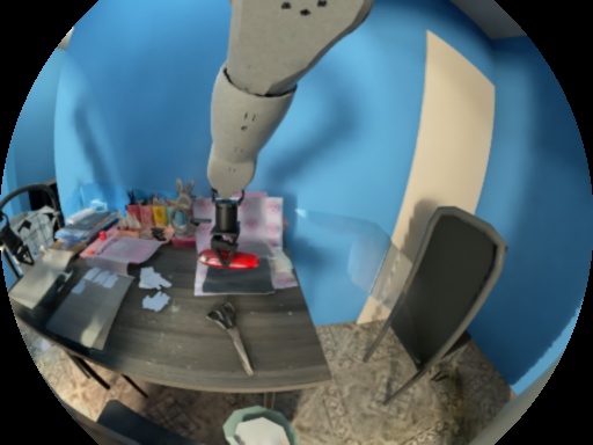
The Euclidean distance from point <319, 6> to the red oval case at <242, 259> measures 52.8cm.
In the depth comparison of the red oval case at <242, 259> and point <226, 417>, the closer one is the red oval case at <242, 259>.
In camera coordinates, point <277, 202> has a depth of 70.7cm.
